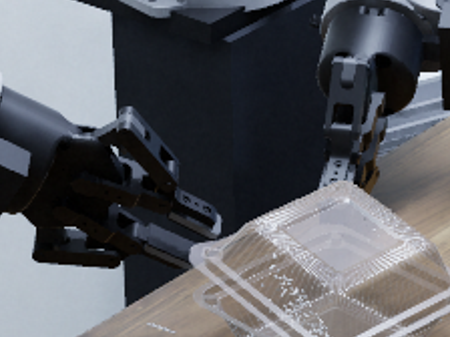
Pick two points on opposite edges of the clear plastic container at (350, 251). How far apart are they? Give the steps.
Actual size ≈ 14.4 cm
Edge pixels: (233, 334), (419, 232)
Size in pixels = √((419 − 233)² + (334 − 232)²) = 212 px
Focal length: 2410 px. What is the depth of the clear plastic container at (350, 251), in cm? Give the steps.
Distance = focal length × actual size ÷ size in pixels = 2410 × 14.4 ÷ 212 = 163.7 cm
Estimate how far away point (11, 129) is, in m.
1.533
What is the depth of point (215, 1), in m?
2.091
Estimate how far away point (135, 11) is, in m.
2.118
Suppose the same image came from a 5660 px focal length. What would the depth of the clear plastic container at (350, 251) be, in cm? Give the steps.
Distance = focal length × actual size ÷ size in pixels = 5660 × 14.4 ÷ 212 = 384.5 cm
